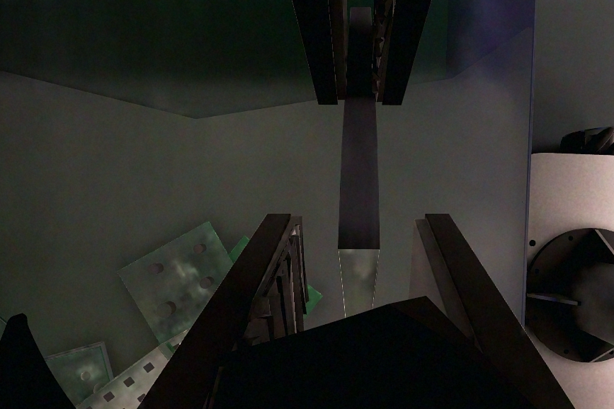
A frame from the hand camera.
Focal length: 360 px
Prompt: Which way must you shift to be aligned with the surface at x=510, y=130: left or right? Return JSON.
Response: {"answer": "right"}

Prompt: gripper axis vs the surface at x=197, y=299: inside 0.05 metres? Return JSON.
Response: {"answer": false}

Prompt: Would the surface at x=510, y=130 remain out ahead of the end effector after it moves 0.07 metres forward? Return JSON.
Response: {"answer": true}

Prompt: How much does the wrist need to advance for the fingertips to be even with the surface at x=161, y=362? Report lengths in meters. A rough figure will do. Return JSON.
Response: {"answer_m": 0.05}

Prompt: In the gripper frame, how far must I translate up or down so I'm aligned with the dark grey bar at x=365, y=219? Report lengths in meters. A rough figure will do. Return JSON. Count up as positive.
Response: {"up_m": 0.01}

